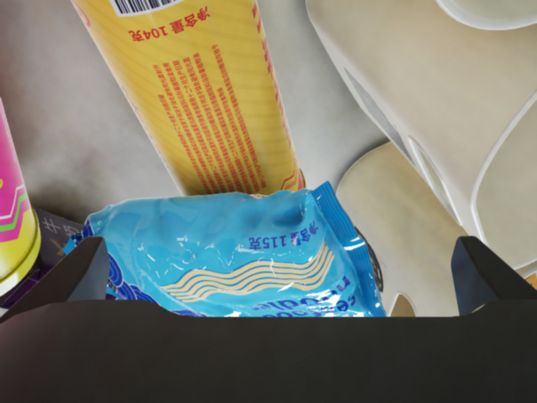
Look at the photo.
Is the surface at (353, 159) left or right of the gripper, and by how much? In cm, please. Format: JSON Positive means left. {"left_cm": -6.1}
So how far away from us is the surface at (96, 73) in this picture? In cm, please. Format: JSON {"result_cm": 27.6}
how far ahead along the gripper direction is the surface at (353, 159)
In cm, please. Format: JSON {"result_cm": 25.5}
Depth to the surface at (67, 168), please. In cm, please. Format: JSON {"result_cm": 30.7}
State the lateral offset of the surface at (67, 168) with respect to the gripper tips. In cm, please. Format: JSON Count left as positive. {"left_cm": 10.8}
